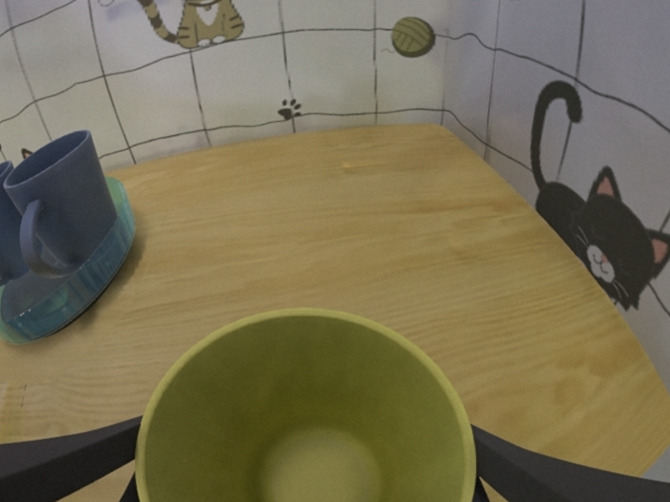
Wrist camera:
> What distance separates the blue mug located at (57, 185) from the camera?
Roughly 0.17 meters.
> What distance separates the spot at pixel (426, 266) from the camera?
Roughly 0.25 meters.
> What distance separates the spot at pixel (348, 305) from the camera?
Roughly 0.22 meters.
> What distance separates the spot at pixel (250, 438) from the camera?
Roughly 0.13 meters.
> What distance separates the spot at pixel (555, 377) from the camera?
Roughly 0.17 meters.
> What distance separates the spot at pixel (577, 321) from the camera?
Roughly 0.20 meters.
